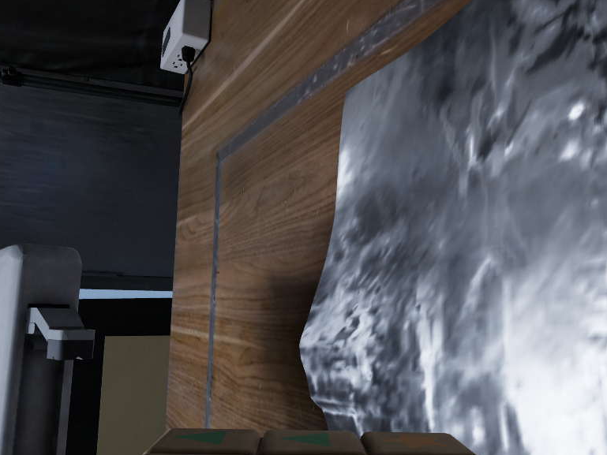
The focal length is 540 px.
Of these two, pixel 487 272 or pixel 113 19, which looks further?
pixel 113 19

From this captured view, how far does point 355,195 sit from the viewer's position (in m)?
0.404

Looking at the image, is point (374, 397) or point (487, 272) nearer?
point (487, 272)

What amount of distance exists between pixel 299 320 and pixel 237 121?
0.307 meters

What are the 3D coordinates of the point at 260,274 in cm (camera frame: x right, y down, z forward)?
(-4.7, 5.0, 58.1)

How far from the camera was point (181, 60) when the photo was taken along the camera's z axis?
89.0cm

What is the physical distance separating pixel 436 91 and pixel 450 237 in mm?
96

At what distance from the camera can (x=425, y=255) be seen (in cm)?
34.1

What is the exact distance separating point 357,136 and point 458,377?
7.46 inches

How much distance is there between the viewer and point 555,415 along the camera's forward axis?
25.1 cm

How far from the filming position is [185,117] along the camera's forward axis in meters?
0.934

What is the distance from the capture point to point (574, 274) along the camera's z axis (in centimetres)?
24.7

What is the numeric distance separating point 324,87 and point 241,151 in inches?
8.18

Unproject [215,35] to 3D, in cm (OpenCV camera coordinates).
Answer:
(-13.3, -29.0, 81.1)

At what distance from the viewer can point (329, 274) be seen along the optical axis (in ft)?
1.375

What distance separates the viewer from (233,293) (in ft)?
2.130
